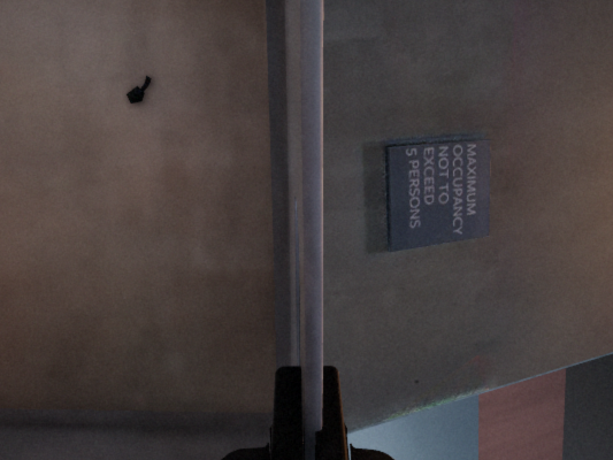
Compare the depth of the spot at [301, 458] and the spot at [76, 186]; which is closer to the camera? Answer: spot at [301, 458]
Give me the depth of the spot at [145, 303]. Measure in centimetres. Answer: 28
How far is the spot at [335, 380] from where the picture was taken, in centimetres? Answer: 13
